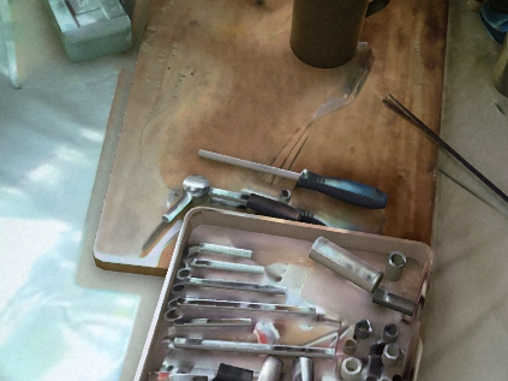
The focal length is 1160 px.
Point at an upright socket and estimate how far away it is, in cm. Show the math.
Pixel: (394, 257)
Endpoints: (391, 281), (398, 251)
Apparent size = √((398 - 391)² + (281 - 251)²) = 31 px
Actual size ≈ 4.2 cm
Depth = focal length · actual size / apparent size = 1160 · 4.2 / 31 = 157.2 cm
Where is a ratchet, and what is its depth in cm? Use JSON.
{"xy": [201, 191], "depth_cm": 152.2}
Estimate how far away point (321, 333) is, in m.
1.455
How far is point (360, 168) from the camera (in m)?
1.595
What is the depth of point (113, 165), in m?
1.554
